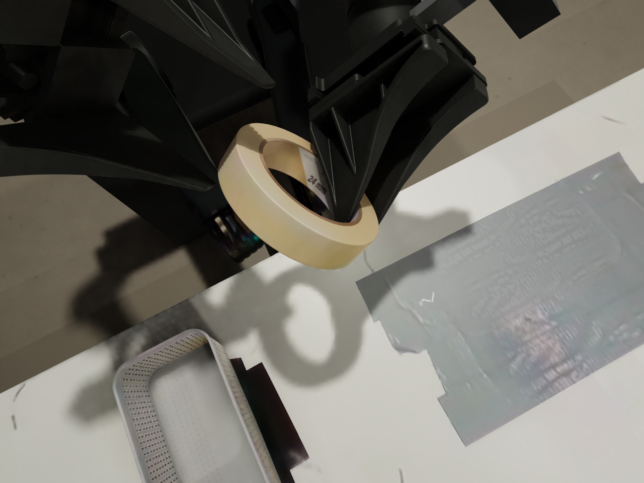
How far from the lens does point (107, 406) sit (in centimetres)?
39.2

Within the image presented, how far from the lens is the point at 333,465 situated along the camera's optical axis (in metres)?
0.37

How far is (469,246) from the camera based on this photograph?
0.43m

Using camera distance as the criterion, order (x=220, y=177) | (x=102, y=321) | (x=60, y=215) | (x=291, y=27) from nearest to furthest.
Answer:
(x=220, y=177) < (x=291, y=27) < (x=102, y=321) < (x=60, y=215)

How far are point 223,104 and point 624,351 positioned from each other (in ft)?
2.67

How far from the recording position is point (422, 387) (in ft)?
1.26

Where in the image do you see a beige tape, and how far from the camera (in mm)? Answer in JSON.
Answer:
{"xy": [262, 211], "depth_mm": 208}

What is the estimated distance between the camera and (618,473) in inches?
13.96

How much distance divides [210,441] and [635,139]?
1.899 feet

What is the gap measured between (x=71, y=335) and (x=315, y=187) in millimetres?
1206

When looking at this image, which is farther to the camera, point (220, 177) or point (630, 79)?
point (630, 79)

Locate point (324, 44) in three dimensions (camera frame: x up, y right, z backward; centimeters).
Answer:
(40.3, 0.5, -79.0)

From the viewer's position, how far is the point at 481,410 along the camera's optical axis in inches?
14.78

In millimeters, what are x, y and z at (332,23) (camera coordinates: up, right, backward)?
(424, 20, -753)

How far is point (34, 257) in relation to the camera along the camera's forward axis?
1.26 m

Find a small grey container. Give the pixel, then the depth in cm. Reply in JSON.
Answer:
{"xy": [193, 369], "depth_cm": 39.6}

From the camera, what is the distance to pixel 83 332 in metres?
1.18

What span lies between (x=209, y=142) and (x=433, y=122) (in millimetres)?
1229

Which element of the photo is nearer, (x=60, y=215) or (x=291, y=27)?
(x=291, y=27)
